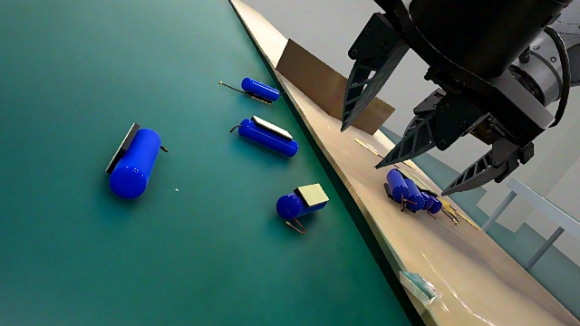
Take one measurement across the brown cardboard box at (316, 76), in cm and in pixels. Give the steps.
Physical span ≈ 6.8 cm
Edge pixels: (304, 95), (326, 63)
Apparent span = √((326 - 304)² + (95 - 63)²) = 39 px
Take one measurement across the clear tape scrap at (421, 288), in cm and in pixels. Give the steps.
Physical span ≈ 2.9 cm
Edge pixels: (403, 271), (436, 302)
Apparent span = √((436 - 403)² + (302 - 271)²) = 45 px
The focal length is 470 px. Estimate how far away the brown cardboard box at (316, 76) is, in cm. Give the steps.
Depth = focal length · physical span / apparent span = 470 · 6.8 / 39 = 81.9 cm
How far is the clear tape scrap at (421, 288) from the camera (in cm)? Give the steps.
Depth = focal length · physical span / apparent span = 470 · 2.9 / 45 = 30.3 cm
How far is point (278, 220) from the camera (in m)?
0.32
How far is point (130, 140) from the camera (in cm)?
25.3
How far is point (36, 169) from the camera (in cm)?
21.4
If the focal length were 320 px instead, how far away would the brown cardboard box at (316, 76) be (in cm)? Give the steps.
Depth = focal length · physical span / apparent span = 320 · 6.8 / 39 = 55.8 cm
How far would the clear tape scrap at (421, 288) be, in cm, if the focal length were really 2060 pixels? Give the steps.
Depth = focal length · physical span / apparent span = 2060 · 2.9 / 45 = 132.8 cm
